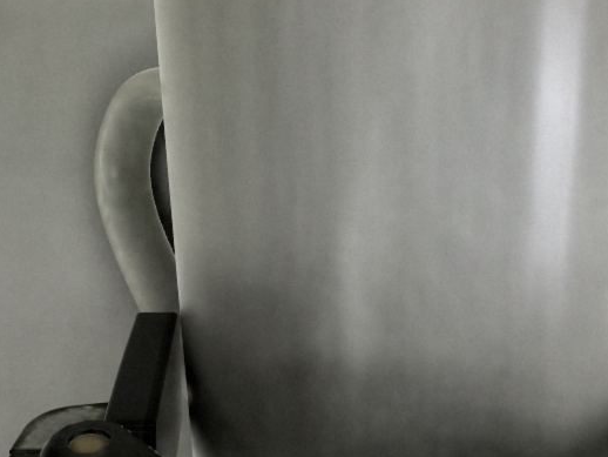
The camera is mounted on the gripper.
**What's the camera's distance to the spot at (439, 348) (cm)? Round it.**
Estimated at 12 cm.

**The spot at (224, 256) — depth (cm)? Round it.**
13 cm from the camera.

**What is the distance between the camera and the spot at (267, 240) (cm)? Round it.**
Somewhere near 12 cm.

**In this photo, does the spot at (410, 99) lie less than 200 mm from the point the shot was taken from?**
yes

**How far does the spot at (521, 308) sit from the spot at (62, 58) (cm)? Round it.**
Looks like 14 cm.

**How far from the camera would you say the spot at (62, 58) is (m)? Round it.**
About 0.21 m.

